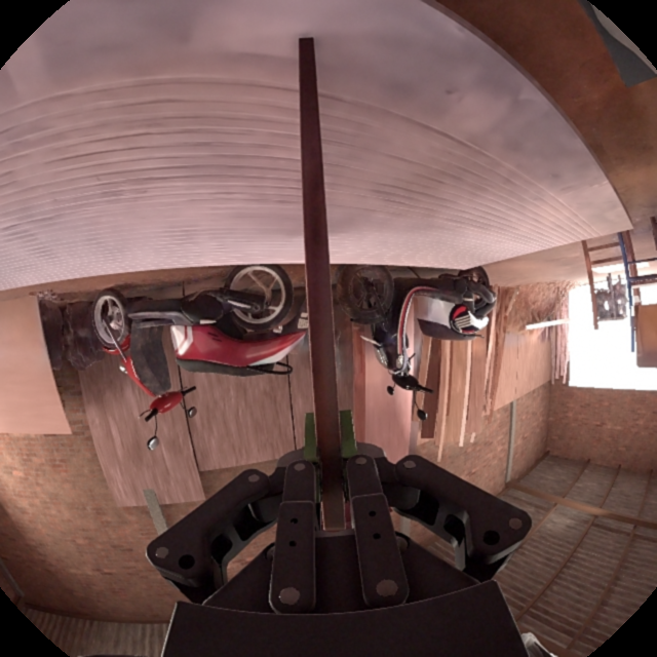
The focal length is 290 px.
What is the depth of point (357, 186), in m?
0.395
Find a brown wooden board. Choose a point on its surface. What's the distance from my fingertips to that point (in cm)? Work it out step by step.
Where the fingertips would meet: pixel (329, 428), depth: about 15.3 cm
Brown wooden board: pixel (309, 125), depth: about 12.6 cm
Ahead = object depth - fingertip depth = 12.6 - 15.3 = -2.7 cm
Right of the fingertips: about -1.0 cm
Down from the fingertips: about -16.2 cm
Total distance = sqrt(ahead^2 + right^2 + down^2) = sqrt((-2.7)^2 + (-1.0)^2 + (-16.2)^2) = 16.5 cm
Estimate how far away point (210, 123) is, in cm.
21.4
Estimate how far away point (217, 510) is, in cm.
8.4
